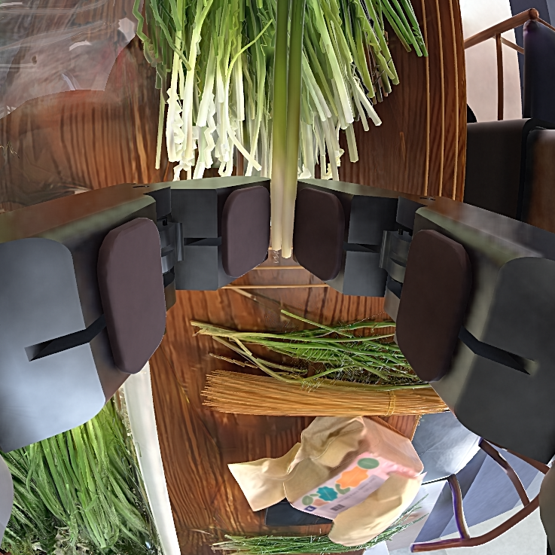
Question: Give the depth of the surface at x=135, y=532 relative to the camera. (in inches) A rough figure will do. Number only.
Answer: 11

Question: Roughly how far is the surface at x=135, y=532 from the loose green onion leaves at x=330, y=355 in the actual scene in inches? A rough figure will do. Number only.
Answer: 12

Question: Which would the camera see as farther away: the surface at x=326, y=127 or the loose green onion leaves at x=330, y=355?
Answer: loose green onion leaves at x=330, y=355

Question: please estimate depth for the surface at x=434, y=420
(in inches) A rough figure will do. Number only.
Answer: 30

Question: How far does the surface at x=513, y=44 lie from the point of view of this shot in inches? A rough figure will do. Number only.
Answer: 23

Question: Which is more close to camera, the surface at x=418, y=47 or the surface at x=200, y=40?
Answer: surface at x=200, y=40

